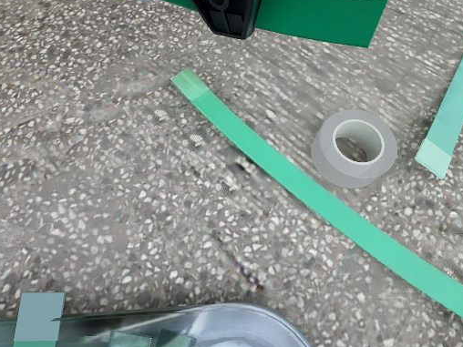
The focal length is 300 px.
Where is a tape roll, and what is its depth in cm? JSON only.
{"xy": [375, 145], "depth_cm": 16.7}
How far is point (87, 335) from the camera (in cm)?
12.6
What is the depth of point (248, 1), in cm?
8.3
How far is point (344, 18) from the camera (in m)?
0.09
